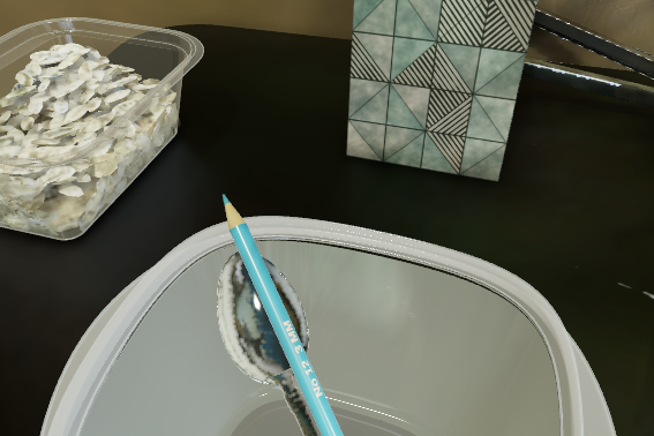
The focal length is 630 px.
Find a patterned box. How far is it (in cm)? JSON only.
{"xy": [412, 62], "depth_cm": 40.8}
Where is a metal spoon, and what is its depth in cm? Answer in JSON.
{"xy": [238, 288], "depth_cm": 26.1}
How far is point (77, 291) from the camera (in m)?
0.347
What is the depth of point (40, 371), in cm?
30.4
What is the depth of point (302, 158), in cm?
45.9
